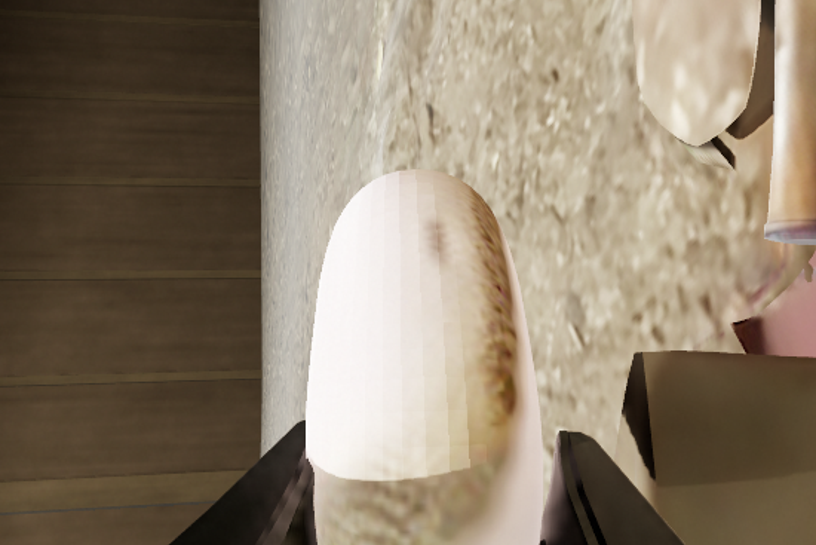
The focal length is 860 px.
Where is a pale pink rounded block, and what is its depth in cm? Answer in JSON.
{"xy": [460, 541], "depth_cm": 7.7}
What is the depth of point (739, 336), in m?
0.337
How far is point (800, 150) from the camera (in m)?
0.263
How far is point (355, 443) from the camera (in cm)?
8.0
